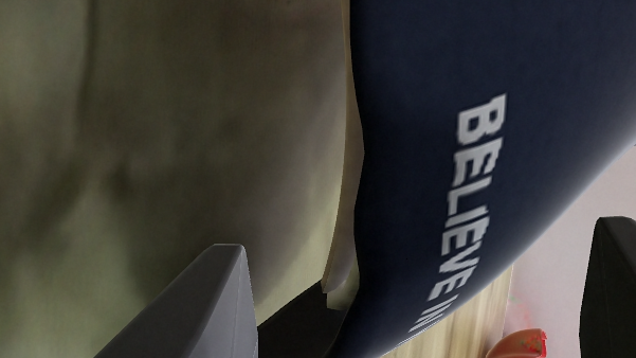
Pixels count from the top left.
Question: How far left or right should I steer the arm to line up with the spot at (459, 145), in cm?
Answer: For the spot at (459, 145): 0.4 centimeters right.

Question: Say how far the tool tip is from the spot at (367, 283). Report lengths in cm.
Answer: The spot at (367, 283) is 1.0 centimeters away.

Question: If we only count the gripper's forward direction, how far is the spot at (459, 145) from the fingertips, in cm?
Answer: Estimated 1.0 centimeters.

